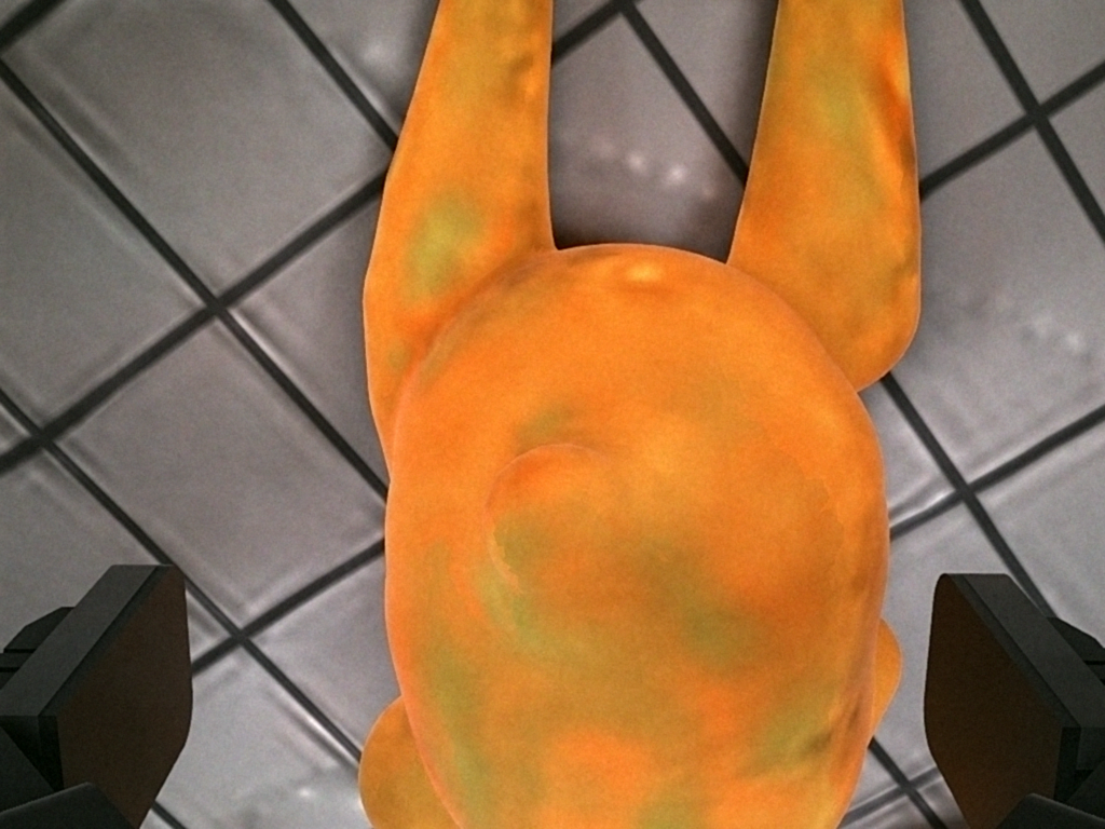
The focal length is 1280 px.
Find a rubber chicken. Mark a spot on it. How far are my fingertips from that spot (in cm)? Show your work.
Where the fingertips would meet: at (558, 624), depth ≈ 15.2 cm
Rubber chicken: at (604, 558), depth ≈ 13.1 cm
Ahead = object depth − fingertip depth = 13.1 − 15.2 = -2.1 cm
Right of the fingertips ≈ 0.5 cm
Down from the fingertips ≈ -1.0 cm
Total distance = √(ahead² + right² + down²) = √((-2.1)² + 0.5² + (-1.0)²) = 2.4 cm
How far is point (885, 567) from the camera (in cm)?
16.3
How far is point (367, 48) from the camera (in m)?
0.181
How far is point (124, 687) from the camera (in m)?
0.125
